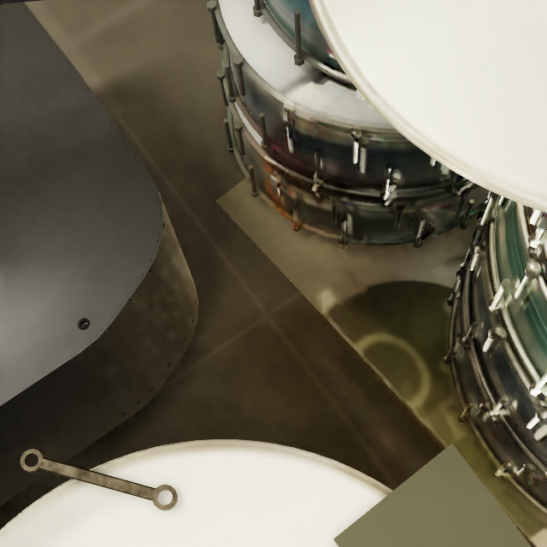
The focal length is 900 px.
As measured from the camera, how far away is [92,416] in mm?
1083

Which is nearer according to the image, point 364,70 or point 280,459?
point 364,70

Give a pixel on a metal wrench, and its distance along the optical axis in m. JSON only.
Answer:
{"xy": [106, 482], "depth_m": 0.793}

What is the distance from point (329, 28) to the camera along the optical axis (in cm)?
49.7

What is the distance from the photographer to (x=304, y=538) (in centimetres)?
78.5

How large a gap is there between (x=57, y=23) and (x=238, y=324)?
63.7 cm

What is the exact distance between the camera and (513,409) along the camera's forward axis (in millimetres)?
1040

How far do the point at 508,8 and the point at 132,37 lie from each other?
113.8 centimetres

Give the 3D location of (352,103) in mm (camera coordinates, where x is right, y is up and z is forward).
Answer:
(91, 196, 1041)

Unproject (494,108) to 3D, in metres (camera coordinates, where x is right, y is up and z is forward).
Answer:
(0.115, 0.086, 0.470)

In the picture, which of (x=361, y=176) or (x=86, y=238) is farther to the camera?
(x=361, y=176)

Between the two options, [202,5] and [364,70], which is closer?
[364,70]

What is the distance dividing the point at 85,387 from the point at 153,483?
22.7cm

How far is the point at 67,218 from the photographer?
96.5 centimetres

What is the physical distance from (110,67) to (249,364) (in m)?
0.572

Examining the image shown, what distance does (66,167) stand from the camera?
988 mm

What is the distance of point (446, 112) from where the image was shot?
0.471 meters

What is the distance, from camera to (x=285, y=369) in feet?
4.303
